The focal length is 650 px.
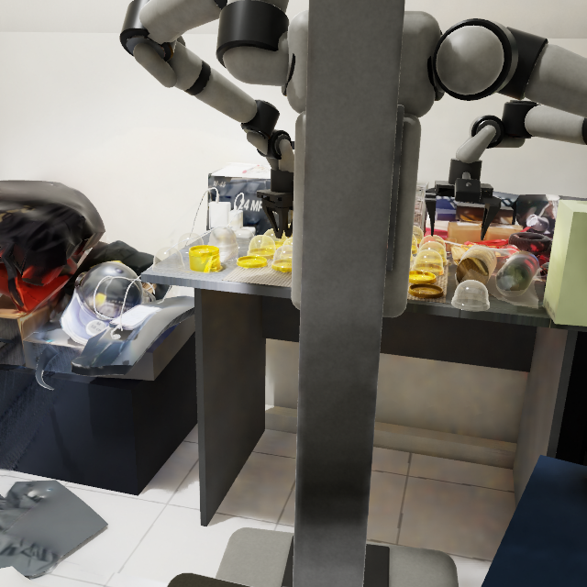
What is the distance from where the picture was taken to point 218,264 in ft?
4.611

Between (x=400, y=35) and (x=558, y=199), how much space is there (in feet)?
3.273

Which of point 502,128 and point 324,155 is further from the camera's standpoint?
point 502,128

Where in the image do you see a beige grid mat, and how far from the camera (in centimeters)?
[239,272], 138.6 centimeters

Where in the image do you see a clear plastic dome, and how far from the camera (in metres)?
(171, 264), 1.375 metres

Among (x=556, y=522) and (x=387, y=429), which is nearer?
(x=556, y=522)

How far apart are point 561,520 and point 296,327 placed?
0.982 metres

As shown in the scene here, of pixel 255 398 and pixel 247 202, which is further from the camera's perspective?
pixel 255 398

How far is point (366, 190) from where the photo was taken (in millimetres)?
746

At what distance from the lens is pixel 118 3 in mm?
1854

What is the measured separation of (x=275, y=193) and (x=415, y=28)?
22.39 inches

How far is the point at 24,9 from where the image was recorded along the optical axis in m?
1.935

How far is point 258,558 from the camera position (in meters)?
1.287

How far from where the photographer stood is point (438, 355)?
5.976 ft

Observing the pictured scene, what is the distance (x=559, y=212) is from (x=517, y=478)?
35.37 inches

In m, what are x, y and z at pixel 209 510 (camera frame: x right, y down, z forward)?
(-0.214, 0.552, 1.658)

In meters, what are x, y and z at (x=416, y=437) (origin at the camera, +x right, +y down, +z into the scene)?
(0.374, 0.438, 1.975)

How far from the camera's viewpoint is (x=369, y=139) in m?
0.728

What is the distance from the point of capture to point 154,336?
5.307 feet
